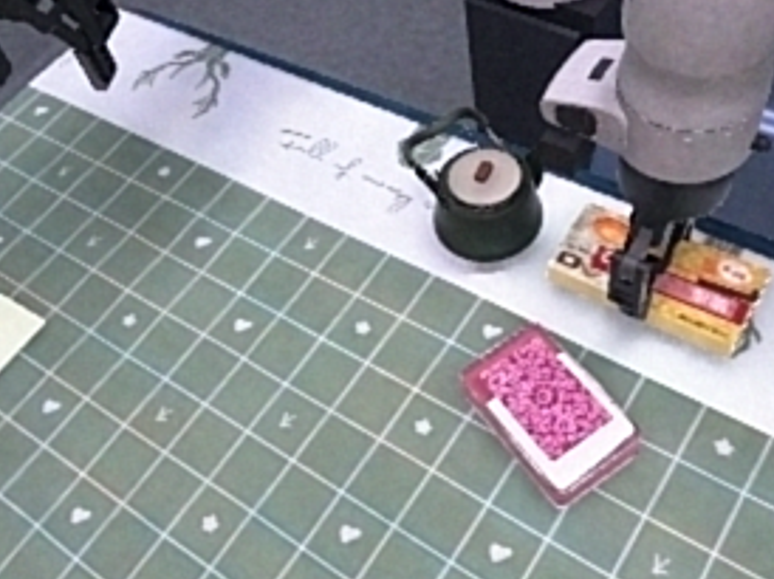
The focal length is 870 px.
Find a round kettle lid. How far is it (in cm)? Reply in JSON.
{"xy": [470, 176], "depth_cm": 72.1}
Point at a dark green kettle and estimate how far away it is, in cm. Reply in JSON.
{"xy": [467, 235], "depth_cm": 72.4}
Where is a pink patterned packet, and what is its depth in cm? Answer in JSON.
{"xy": [549, 396], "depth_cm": 64.5}
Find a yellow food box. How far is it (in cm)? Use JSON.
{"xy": [696, 297], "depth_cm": 66.6}
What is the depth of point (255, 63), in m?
0.956
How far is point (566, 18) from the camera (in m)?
0.903
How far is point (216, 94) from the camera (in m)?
0.938
